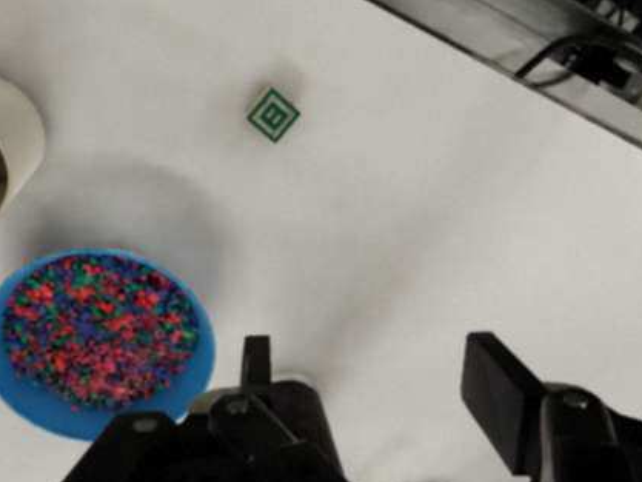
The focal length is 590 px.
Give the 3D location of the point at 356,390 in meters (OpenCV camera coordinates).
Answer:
(0.034, 0.149, 0.576)

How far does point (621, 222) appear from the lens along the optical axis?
0.56 m

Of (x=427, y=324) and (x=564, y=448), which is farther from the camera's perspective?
(x=427, y=324)

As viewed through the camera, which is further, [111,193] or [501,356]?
[111,193]

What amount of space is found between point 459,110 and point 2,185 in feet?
1.16

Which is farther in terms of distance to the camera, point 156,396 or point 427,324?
point 427,324

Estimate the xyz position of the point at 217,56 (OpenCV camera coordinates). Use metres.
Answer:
(-0.076, -0.131, 0.430)

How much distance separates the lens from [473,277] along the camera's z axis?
0.55 meters

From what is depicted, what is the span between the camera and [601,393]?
63.9cm

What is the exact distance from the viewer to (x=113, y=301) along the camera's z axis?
1.453ft

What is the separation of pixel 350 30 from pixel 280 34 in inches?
1.98

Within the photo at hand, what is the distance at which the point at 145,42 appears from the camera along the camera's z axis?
41.7 cm

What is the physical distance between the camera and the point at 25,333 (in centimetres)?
43.1

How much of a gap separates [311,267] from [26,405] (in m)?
0.26

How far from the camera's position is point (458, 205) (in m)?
0.52

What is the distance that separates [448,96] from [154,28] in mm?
225

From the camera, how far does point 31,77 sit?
410 mm

